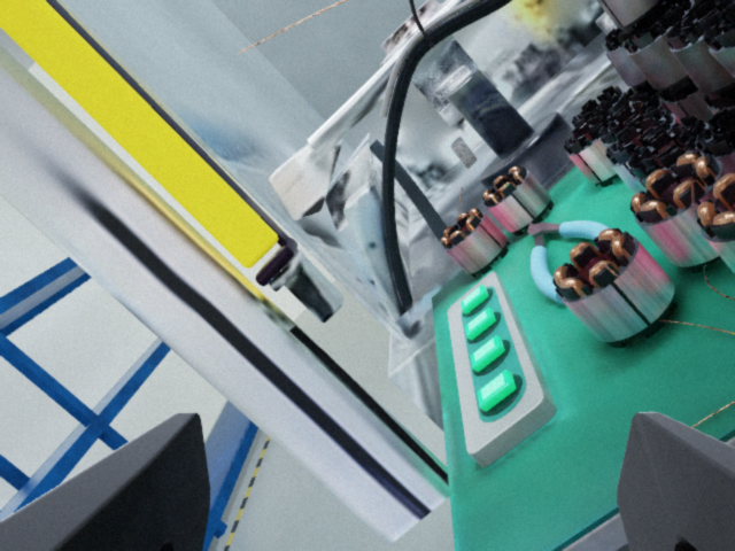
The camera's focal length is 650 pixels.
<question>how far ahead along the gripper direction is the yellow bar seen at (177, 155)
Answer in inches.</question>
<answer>Roughly 12.1 inches ahead of the tips.</answer>
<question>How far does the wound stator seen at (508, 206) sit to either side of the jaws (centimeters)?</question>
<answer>8.7 centimeters to the right, approximately.</answer>
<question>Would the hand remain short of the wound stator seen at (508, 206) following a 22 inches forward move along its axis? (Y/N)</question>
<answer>N</answer>
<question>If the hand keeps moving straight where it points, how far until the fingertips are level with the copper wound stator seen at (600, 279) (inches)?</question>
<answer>Something like 6.1 inches.</answer>
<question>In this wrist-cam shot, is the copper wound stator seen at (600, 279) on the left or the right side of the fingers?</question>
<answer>It's right for the copper wound stator seen at (600, 279).</answer>
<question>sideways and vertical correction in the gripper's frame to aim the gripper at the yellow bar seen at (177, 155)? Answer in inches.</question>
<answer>The alignment correction needed for the yellow bar seen at (177, 155) in the end effector's frame is 4.6 inches to the left and 1.7 inches down.</answer>
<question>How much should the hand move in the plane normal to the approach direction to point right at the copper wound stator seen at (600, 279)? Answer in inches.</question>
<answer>The in-plane displacement from the gripper axis to the copper wound stator seen at (600, 279) amounts to 3.2 inches to the right and 2.0 inches down.</answer>
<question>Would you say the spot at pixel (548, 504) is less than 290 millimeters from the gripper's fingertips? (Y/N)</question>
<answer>Y</answer>
